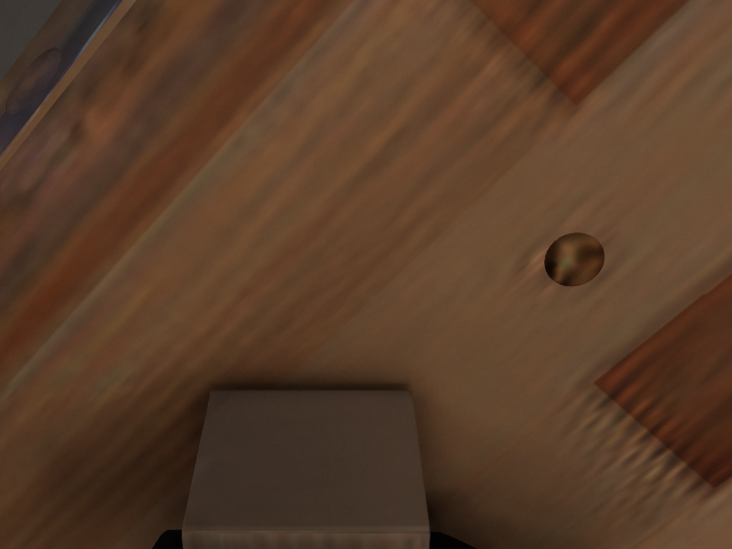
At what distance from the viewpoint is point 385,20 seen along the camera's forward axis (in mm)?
112

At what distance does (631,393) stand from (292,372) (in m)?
0.049

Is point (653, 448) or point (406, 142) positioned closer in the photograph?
point (406, 142)

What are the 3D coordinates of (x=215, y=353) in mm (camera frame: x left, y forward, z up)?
(21, 132, -11)

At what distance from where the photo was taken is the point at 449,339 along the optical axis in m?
0.132

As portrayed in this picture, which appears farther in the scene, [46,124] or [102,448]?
[102,448]

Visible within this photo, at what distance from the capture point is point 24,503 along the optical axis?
0.471 ft

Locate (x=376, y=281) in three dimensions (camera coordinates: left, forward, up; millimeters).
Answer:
(-1, 127, -1)

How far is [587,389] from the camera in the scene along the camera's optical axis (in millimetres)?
136

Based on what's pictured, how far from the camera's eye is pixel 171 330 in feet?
0.427

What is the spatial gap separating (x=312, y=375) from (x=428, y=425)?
0.019 m

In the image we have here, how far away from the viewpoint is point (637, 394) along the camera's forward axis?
0.136 m

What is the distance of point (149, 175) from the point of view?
120 millimetres

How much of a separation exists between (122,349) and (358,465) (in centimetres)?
3.9

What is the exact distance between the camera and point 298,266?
126mm

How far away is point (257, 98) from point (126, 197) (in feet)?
0.072

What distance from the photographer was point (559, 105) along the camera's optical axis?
4.60 inches

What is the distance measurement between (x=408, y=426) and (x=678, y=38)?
0.059m

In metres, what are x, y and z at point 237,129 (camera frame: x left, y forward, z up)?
(0.016, 0.118, 0.018)

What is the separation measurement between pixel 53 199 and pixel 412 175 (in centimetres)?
4.7
